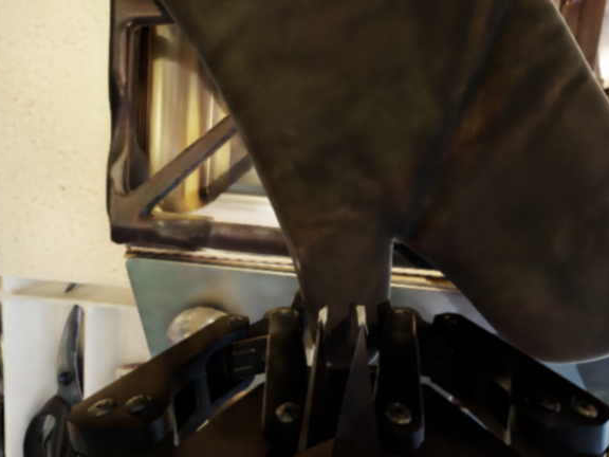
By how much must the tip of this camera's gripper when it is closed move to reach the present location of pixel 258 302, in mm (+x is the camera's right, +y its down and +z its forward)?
(-51, 9, 33)

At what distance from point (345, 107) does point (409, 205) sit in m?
0.048

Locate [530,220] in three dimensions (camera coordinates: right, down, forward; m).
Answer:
(0.096, -0.003, 0.116)

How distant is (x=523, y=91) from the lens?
10.7 cm

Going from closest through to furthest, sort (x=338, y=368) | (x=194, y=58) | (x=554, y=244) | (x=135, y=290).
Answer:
(x=338, y=368) → (x=554, y=244) → (x=135, y=290) → (x=194, y=58)

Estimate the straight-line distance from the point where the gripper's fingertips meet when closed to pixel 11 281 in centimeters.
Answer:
40.9

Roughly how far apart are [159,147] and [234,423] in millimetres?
195

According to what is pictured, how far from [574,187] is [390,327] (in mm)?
94

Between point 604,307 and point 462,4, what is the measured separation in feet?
0.461

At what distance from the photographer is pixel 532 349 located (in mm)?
130

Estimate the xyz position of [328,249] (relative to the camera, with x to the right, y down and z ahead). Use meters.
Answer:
(0.011, 0.009, 0.129)

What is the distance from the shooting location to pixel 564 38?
103 mm

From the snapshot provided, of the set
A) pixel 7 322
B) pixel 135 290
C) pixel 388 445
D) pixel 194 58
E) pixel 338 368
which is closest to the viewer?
pixel 388 445

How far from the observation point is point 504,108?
0.357 feet

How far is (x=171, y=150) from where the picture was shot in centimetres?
22.6

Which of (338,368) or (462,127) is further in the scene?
(462,127)

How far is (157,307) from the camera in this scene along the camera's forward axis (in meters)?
0.217

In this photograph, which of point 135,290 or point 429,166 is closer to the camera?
point 429,166

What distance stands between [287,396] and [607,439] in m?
0.078

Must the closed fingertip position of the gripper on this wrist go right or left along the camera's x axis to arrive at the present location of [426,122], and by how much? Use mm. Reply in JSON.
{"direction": "right", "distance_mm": 27}

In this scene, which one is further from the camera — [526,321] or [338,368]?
[526,321]

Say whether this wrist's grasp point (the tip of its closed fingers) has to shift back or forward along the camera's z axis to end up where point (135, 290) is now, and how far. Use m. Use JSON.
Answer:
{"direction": "forward", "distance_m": 0.042}

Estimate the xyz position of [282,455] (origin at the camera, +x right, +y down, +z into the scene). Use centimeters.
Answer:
(-0.4, 4.8, 6.4)

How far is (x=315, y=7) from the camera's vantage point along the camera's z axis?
0.116 meters

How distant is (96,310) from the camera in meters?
0.382

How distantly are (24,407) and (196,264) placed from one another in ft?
1.308

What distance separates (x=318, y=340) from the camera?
3.12 inches
